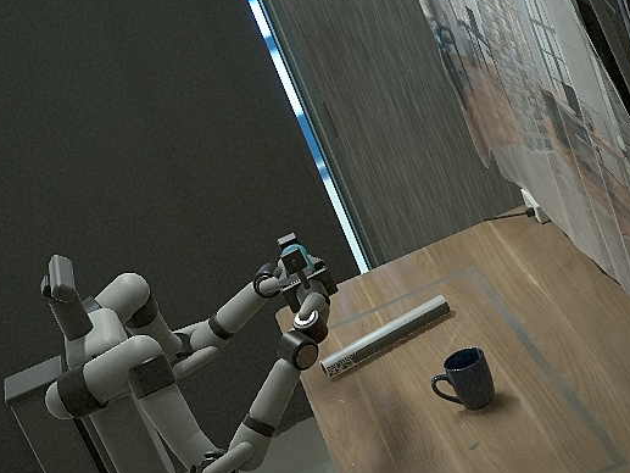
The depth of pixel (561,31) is three hundred twenty-eight centimetres.
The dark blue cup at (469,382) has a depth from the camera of three hundred sixty centimetres.
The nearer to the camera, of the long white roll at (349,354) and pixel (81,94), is the long white roll at (349,354).
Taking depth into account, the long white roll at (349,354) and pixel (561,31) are one hundred one centimetres apart.
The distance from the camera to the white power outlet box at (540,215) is four hundred twenty-eight centimetres.
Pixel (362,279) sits four hundred forty centimetres from the camera.
